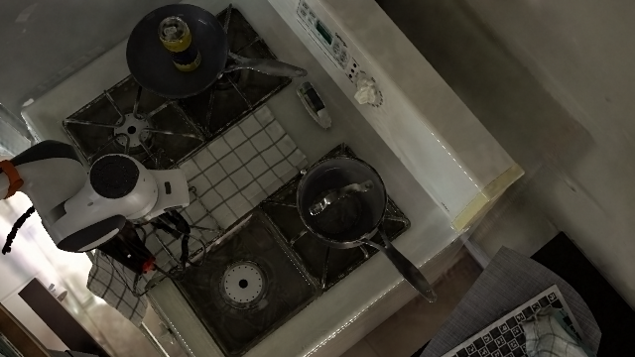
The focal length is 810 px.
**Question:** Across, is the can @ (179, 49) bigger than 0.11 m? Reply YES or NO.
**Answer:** NO

